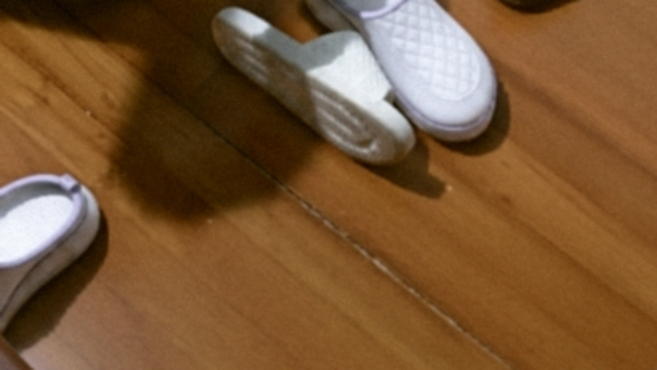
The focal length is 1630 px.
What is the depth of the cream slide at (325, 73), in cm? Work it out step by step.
Actual size ≈ 22.7 cm
Endpoints: (250, 13), (413, 143)
Size in pixels = √((413 − 250)² + (143 − 13)²) = 208 px
Depth = focal length × actual size / size in pixels = 1630 × 22.7 / 208 = 177.9 cm
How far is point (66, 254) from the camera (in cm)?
162.4
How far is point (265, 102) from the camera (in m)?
1.754
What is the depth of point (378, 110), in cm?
163.0
